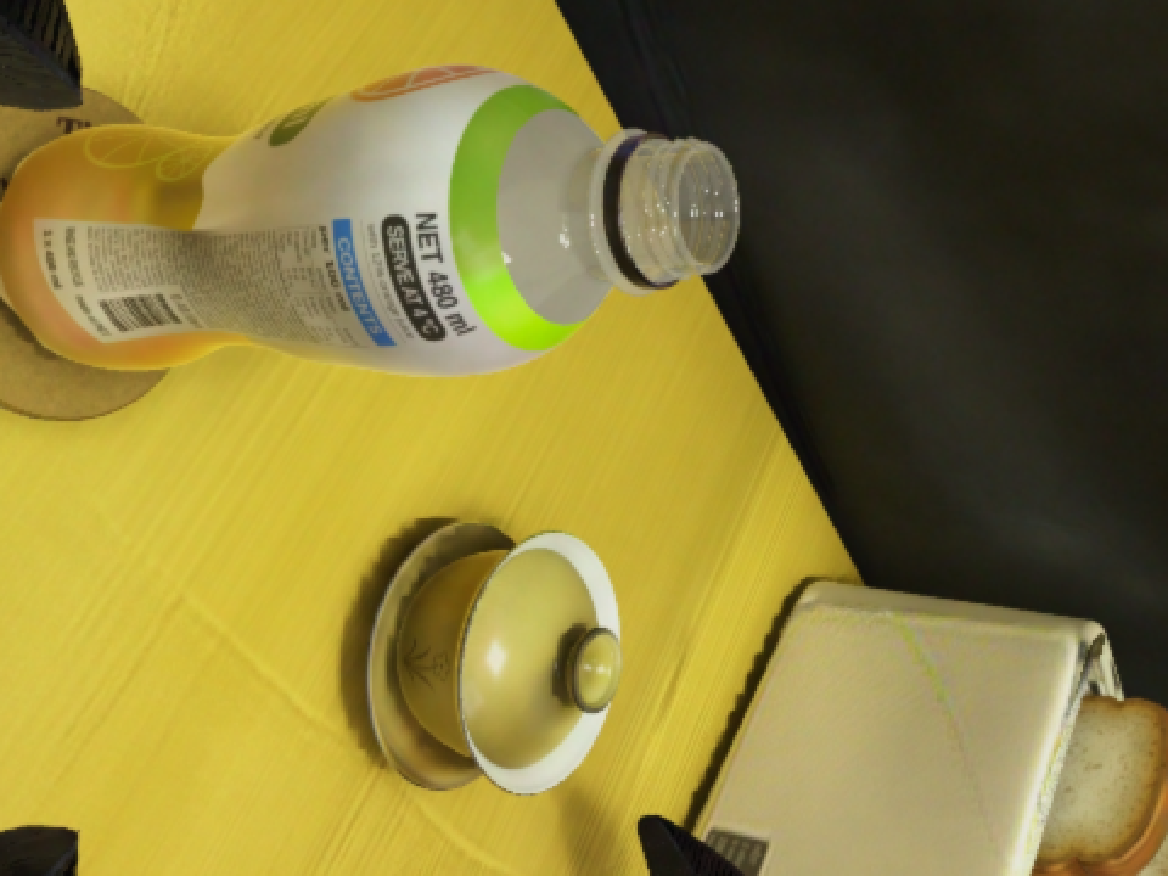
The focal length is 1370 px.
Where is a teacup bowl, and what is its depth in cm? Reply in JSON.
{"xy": [453, 611], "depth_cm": 46.5}
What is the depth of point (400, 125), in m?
0.27
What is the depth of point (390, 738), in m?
0.48
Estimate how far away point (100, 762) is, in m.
0.41
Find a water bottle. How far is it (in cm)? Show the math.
Location: (298, 244)
Edge pixels: (362, 85), (362, 369)
Size in pixels = 369 - 85 = 284 px
Actual size ≈ 6.0 cm
Depth = focal length · actual size / size in pixels = 1370 · 6.0 / 284 = 28.9 cm
